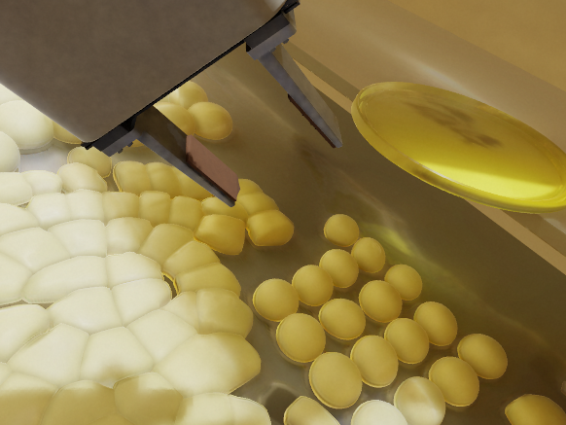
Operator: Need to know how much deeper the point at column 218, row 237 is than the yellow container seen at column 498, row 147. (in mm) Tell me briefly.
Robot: Around 127 millimeters deeper.
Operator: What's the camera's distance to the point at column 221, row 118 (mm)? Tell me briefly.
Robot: 834 millimeters.
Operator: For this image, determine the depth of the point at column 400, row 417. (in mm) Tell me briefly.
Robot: About 492 millimeters from the camera.
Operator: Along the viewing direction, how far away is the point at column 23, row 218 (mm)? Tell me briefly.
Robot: That's 567 millimeters.
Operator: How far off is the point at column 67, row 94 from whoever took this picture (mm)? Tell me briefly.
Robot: Approximately 270 millimeters.
